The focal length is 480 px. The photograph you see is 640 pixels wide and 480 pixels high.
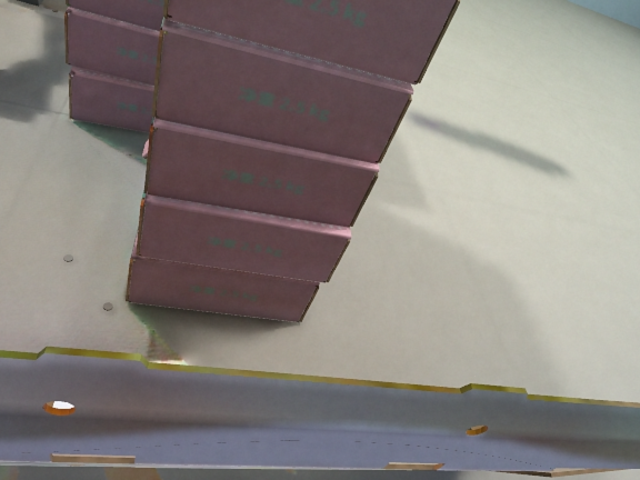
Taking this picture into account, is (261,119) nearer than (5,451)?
No

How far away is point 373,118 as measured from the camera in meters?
0.506

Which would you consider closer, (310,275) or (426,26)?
(426,26)

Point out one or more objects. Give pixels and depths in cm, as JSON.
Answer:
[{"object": "fruit box", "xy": [337, 181], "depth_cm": 55.1}]

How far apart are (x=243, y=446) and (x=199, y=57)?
1.127 ft

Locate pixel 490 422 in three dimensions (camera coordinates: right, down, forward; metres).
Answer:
(0.088, 0.094, 0.247)

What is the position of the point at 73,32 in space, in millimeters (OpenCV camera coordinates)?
(-401, -338, 780)

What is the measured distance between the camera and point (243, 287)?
25.66 inches

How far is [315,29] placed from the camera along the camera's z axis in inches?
17.12

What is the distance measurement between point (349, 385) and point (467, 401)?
6.3 centimetres

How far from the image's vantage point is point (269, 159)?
0.517 m

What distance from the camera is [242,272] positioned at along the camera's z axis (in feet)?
2.075

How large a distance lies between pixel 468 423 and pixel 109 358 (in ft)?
0.577

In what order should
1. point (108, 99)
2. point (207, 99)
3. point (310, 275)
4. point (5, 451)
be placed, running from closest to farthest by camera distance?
point (5, 451)
point (207, 99)
point (310, 275)
point (108, 99)

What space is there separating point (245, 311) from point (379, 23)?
0.425 metres

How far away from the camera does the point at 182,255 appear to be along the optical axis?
0.591 metres

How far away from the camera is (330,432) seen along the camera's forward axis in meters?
0.235

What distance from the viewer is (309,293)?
676mm
